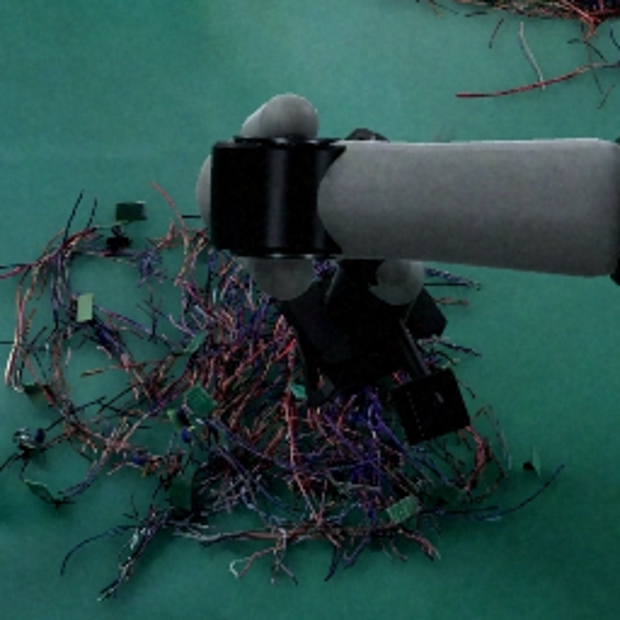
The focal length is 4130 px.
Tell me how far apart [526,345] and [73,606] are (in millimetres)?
461

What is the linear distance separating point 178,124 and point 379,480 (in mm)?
439

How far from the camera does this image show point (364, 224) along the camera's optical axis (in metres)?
2.36

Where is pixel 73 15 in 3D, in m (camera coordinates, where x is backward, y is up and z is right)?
(-3.330, 0.237, -0.191)

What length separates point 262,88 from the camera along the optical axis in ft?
10.77

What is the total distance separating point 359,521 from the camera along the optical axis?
2.89 m

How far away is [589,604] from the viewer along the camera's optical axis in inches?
112.34

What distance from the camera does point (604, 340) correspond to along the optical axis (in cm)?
308.5

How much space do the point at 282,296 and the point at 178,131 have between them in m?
0.84

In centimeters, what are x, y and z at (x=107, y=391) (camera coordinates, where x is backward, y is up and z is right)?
(-296.8, -5.8, -14.5)

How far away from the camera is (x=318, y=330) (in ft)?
9.19

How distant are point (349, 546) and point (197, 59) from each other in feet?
1.90

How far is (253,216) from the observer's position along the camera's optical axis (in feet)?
7.75

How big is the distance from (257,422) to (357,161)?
2.048ft

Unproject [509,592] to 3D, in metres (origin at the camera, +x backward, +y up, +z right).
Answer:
(-2.853, -0.195, 0.138)

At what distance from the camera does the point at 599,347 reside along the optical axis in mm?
3078

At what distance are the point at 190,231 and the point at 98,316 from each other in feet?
0.43

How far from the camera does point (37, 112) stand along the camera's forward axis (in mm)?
3221
